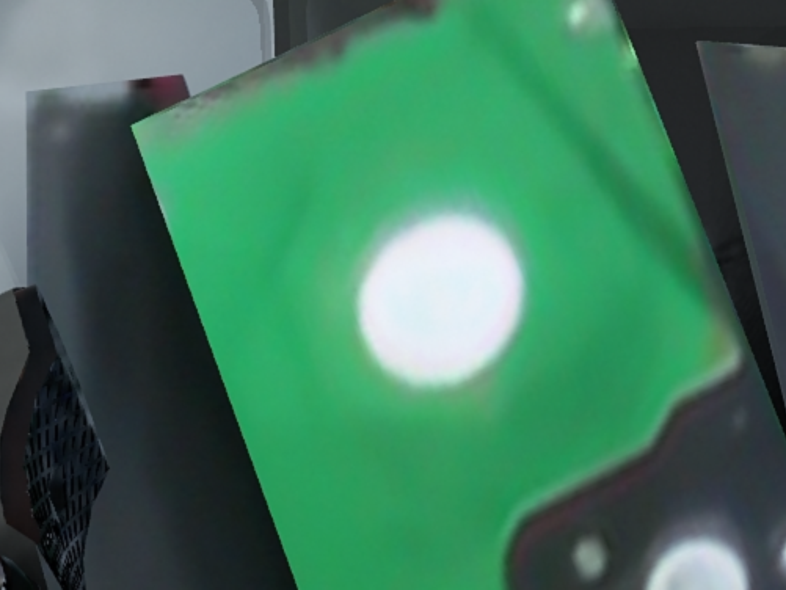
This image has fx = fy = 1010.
<question>What lateral offset separates pixel <440, 178> from the gripper's fingertips? Reply in plain English.</question>
<answer>Compared with the fingertips, pixel <440, 178> sits off to the side by 0.7 cm left.</answer>
<question>Along the direction of approach, how far does pixel <440, 178> lie ahead of the tips? Reply in plain English.</question>
<answer>Moving straight along its axis, the tool tip reaches the level of pixel <440, 178> after 1.1 cm.</answer>
<question>How far in the gripper's pointing direction does pixel <771, 104> lie beyond the fingertips? Reply in plain English.</question>
<answer>Depth-wise, along the approach, pixel <771, 104> lies in front of the fingers by 3.1 cm.</answer>
<question>Sideways move to line up with pixel <771, 104>, please. Reply in plain English.</question>
<answer>The left/right gap between the gripper fingers and pixel <771, 104> measures 4.3 cm right.</answer>
